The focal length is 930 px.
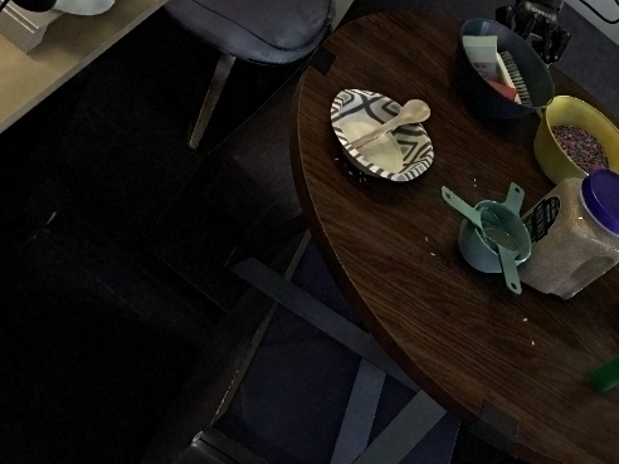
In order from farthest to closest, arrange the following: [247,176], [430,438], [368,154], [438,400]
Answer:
[247,176], [430,438], [368,154], [438,400]

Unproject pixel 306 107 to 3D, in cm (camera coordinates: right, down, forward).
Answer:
(-0.4, -15.9, 119.6)

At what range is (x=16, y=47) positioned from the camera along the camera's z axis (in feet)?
4.44

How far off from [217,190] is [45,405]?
1.905 feet

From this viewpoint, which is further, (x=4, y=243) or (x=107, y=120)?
(x=107, y=120)

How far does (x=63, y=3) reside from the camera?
1354 mm

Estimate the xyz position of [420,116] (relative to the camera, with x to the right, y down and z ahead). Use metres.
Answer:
(0.147, -0.153, 1.232)

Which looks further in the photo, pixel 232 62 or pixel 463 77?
pixel 232 62

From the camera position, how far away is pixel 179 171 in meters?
2.54

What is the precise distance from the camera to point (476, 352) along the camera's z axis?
3.602 feet

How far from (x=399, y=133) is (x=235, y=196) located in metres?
0.85

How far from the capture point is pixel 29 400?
1.95 m

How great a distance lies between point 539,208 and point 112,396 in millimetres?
1178

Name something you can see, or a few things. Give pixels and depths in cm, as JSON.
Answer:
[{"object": "teal container", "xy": [518, 233], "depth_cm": 119.7}]

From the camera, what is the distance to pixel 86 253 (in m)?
2.23

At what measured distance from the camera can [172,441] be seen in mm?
1665

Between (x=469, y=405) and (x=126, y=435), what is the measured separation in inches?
45.39

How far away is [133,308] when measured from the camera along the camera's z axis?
221.0 centimetres
